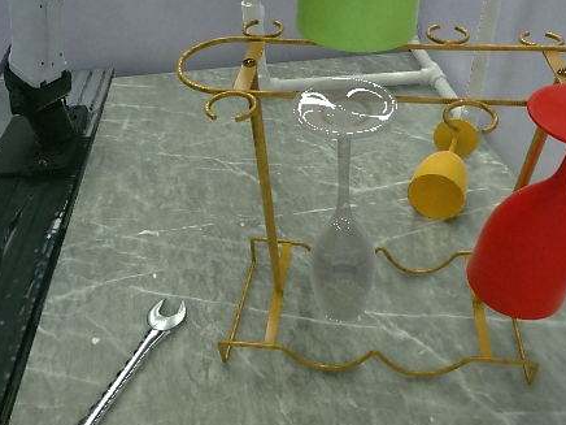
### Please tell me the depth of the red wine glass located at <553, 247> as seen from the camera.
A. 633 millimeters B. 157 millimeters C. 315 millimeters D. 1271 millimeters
C. 315 millimeters

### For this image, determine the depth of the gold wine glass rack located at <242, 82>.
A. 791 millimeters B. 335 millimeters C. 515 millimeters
B. 335 millimeters

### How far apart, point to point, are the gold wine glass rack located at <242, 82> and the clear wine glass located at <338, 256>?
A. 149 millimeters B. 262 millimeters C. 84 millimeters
A. 149 millimeters

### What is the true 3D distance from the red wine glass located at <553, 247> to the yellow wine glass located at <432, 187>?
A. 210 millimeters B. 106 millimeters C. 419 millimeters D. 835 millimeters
C. 419 millimeters

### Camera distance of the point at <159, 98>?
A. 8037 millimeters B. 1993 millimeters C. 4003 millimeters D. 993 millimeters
D. 993 millimeters

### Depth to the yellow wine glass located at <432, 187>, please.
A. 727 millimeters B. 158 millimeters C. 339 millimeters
A. 727 millimeters

